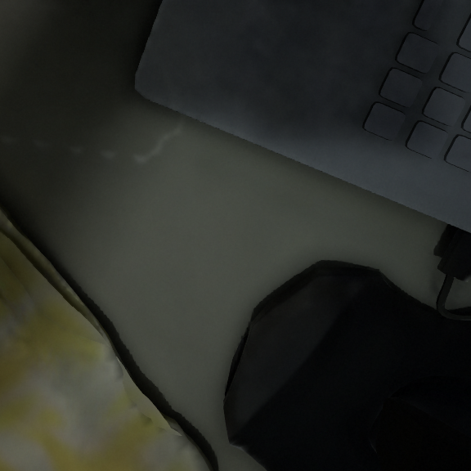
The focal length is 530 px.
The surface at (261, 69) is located 6.4 inches from the end effector's fingertips.
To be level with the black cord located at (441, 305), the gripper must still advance 5.3 inches.
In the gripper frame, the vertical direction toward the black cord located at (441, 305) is down.
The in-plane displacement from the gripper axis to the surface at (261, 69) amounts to 1.6 inches right and 2.3 inches up.
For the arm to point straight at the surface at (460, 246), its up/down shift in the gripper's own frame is 0.8 inches down.
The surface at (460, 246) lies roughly 7.6 inches from the fingertips.
